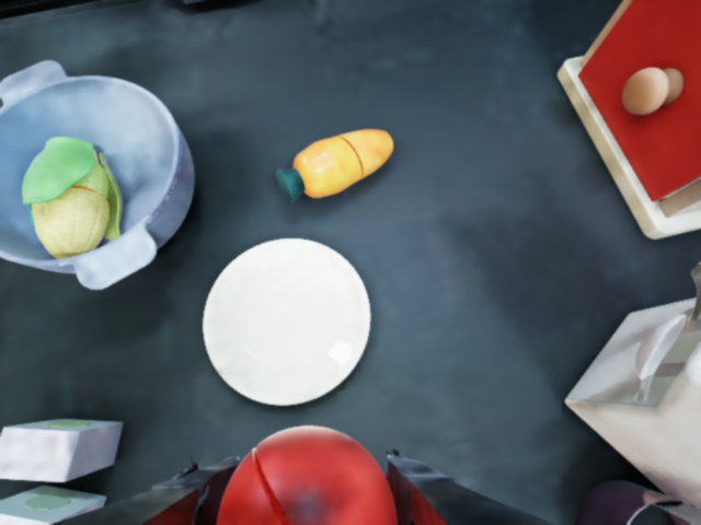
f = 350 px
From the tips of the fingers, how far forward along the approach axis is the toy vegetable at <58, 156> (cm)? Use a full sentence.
Depth-wise, along the approach, the toy vegetable at <58, 156> lies in front of the fingers by 10.2 cm.
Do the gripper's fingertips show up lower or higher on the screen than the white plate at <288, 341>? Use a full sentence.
The gripper's fingertips are lower in the camera image.
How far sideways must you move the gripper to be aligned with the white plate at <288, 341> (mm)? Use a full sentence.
The lateral move that lines the hand up with the white plate at <288, 341> is 25 mm to the left.
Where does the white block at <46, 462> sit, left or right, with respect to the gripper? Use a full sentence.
The white block at <46, 462> is positioned to the gripper's left.
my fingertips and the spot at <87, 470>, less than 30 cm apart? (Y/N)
Y
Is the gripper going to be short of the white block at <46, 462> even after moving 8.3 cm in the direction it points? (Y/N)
N
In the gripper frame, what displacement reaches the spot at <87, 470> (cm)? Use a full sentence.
It's 11.8 cm to the left, 3.7 cm down and 5.8 cm forward in the gripper's frame.
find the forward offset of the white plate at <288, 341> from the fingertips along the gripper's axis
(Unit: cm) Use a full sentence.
To be level with the white plate at <288, 341>, the gripper must still advance 10.1 cm.
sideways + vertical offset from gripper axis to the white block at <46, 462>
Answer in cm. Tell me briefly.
You'd move 12.8 cm to the left and 2.5 cm down.
